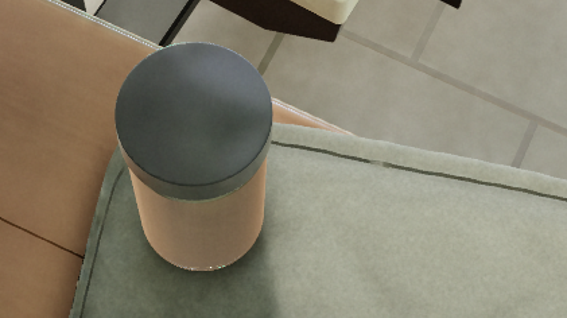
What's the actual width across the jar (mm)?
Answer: About 40mm.
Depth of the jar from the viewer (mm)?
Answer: About 340mm.
